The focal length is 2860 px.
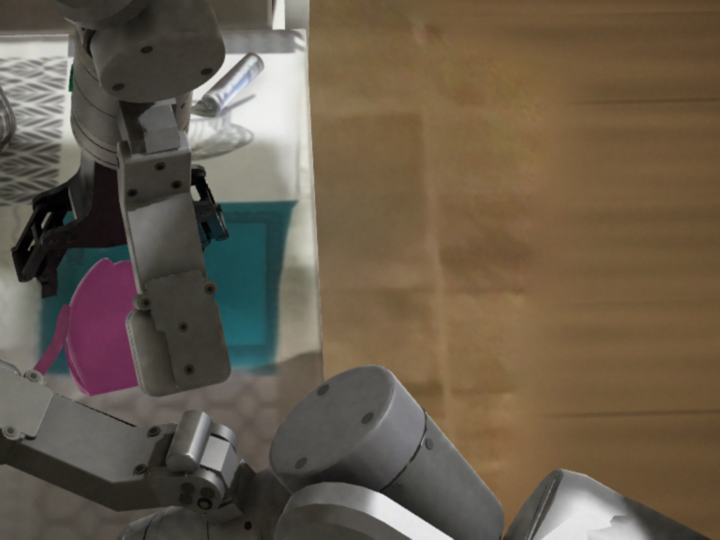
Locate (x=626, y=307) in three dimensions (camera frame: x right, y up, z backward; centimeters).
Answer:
(25.6, -3.6, -274.6)

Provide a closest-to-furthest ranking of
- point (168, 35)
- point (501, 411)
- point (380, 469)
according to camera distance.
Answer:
point (380, 469) < point (168, 35) < point (501, 411)

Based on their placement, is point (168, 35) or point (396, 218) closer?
point (168, 35)

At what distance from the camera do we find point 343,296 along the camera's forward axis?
2753 mm

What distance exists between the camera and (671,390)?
2.664 metres

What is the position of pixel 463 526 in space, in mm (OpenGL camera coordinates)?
(38, -94, -1054)

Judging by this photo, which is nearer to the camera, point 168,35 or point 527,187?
point 168,35

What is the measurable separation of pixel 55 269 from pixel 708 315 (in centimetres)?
136.2

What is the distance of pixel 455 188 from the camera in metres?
2.869

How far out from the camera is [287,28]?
1743mm

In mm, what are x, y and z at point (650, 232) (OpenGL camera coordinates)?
(286, 37, -2825)

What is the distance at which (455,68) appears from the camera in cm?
301.0

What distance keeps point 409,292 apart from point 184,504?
169.0 cm

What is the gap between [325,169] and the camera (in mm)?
2890

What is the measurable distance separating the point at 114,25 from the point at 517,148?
1.711 meters

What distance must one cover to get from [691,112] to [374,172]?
0.342 m

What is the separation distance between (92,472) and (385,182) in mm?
1815

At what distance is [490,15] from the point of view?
3.077 metres

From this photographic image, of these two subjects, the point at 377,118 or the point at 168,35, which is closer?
the point at 168,35

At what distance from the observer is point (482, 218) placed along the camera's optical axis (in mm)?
2837

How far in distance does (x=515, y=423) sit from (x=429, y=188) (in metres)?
0.334

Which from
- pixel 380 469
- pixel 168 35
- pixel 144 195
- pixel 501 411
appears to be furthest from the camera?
pixel 501 411

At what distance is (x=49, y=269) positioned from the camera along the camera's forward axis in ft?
4.809
